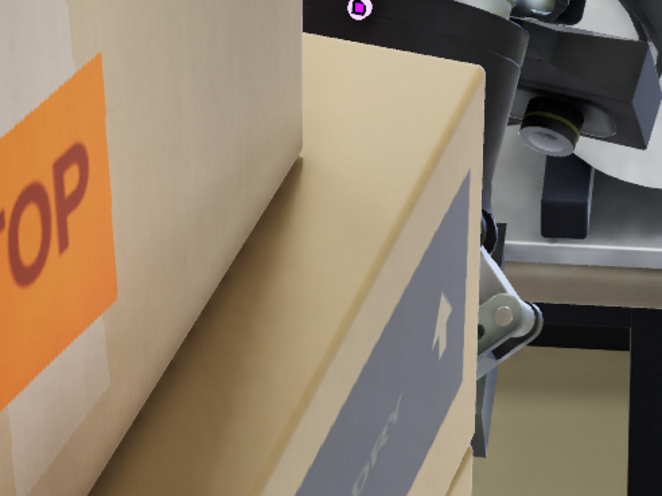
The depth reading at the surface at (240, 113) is 74.1 cm.
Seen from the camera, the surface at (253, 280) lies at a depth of 75.5 cm.
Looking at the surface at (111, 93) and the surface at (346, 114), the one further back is the surface at (346, 114).
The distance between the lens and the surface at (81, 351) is 67.7 cm.
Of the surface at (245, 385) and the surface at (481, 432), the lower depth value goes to the surface at (245, 385).
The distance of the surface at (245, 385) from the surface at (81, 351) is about 5.9 cm.
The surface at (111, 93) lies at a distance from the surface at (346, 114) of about 14.6 cm.
